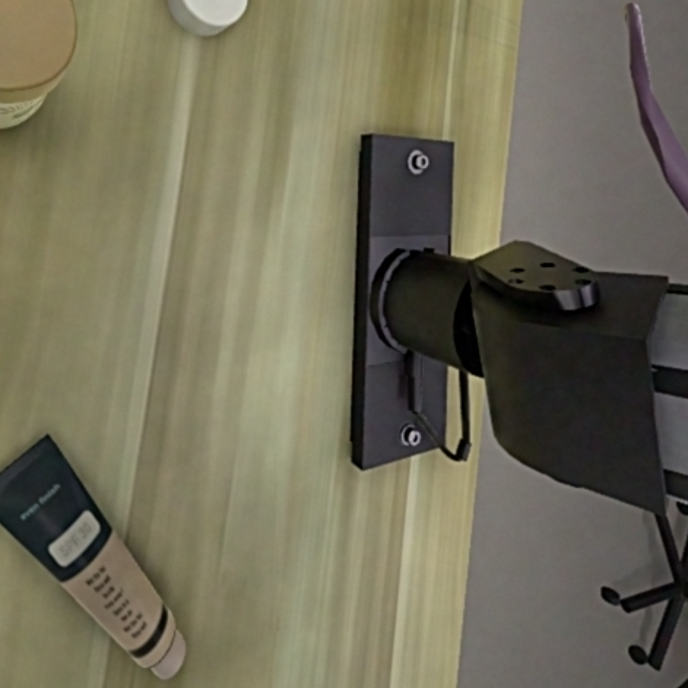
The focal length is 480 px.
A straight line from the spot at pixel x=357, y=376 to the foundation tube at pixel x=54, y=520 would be 18 centimeters long.
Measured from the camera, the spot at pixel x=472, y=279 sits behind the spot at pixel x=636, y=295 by 4 centimeters.
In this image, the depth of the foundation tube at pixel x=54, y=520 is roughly 23 centimeters.
